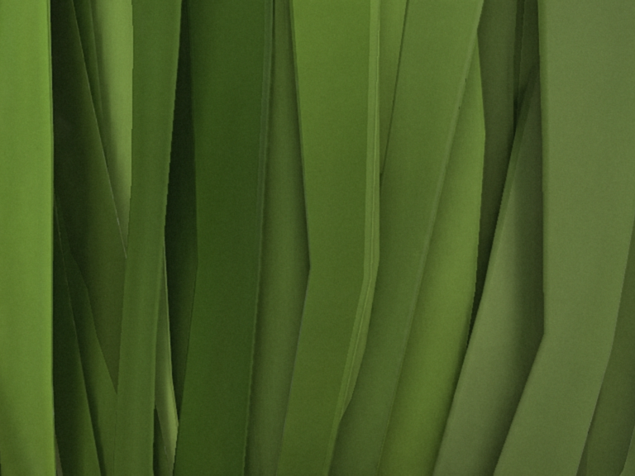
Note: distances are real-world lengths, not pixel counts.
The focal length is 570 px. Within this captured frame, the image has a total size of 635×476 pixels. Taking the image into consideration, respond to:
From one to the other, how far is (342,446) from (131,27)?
0.050 m

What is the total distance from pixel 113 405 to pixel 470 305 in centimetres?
4.2

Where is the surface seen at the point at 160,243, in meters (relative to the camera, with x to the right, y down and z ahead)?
(-0.015, 0.001, 0.054)

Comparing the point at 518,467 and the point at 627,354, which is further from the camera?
the point at 627,354

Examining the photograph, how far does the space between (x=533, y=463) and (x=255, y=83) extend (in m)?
0.043

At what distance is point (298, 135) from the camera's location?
0.056m

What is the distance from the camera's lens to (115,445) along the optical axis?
6.2 centimetres

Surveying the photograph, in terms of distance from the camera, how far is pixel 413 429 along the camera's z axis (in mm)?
64

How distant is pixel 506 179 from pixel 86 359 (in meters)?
0.052

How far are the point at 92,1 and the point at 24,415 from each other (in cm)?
4.7

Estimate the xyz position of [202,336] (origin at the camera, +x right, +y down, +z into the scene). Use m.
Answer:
(-0.012, 0.010, 0.060)

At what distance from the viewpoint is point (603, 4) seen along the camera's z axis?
53 millimetres

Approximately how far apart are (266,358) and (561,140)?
0.036 metres

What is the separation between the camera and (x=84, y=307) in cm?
6.6

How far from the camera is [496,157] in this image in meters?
0.063

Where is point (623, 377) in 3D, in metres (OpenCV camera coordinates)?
(0.038, 0.017, 0.074)

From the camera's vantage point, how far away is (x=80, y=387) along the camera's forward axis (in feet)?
0.214

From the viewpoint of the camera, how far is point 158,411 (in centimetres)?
6.5

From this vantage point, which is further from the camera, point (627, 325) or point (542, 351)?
point (627, 325)

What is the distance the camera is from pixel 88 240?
63mm
